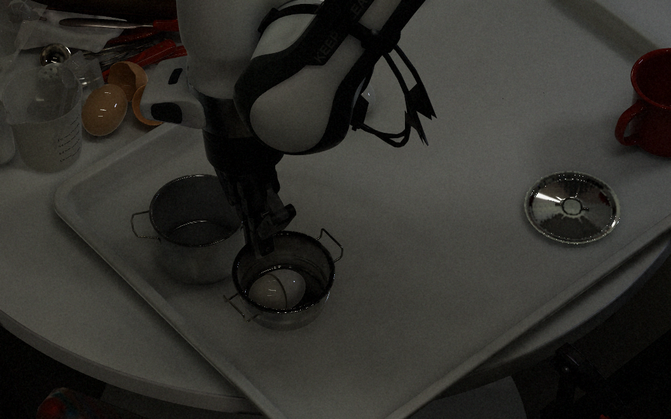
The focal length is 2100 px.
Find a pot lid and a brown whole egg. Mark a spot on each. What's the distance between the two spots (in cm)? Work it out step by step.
Pot lid: at (587, 200), depth ≈ 218.9 cm
Brown whole egg: at (107, 101), depth ≈ 223.6 cm
Difference in the image plane ≈ 51.5 cm
Depth difference = 223.6 − 218.9 = 4.7 cm
Straight-line distance = √(difference in the image plane² + depth difference²) = √(51.5² + 4.7²) = 51.7 cm
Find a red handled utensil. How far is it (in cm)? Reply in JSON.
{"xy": [170, 26], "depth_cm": 233.0}
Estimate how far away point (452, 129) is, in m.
2.261
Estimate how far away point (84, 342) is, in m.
2.078
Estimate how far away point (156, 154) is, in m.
2.227
